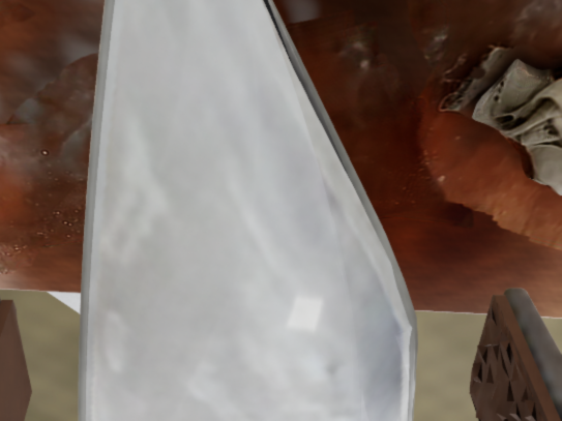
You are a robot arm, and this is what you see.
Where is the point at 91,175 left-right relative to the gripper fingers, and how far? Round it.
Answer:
left: 3 centimetres
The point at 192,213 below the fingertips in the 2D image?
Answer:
no
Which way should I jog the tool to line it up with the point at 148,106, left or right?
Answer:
left
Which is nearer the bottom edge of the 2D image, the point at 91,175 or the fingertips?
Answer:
the fingertips
